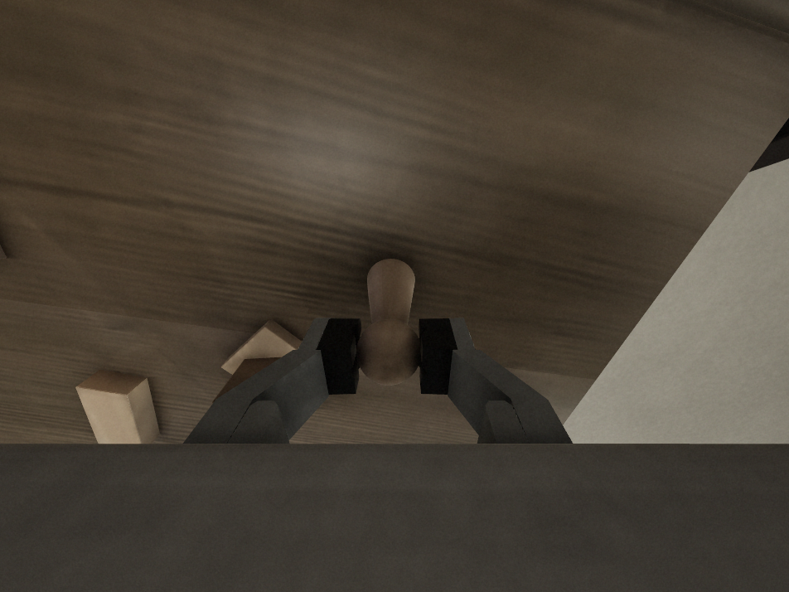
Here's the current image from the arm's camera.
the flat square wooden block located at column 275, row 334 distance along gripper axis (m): 0.044
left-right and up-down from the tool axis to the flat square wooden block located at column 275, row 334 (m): left 0.068 and down 0.037
